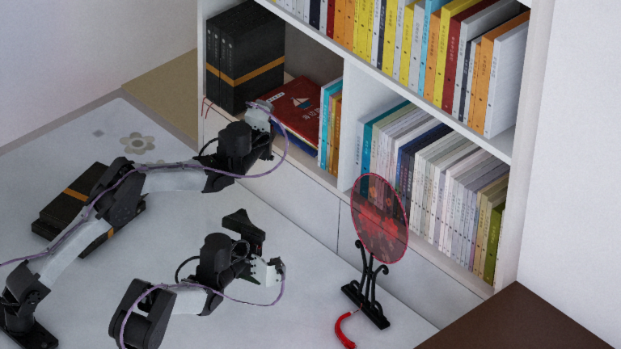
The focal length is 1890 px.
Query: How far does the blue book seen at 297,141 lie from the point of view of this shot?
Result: 441 cm
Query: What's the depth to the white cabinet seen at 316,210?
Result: 439 cm
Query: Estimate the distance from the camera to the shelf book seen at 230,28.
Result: 437 cm
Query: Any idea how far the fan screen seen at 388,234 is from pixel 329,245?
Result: 34 cm
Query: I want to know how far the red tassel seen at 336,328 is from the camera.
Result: 420 cm
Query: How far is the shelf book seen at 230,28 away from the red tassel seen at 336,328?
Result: 74 cm
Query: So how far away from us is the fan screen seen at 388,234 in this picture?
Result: 410 cm
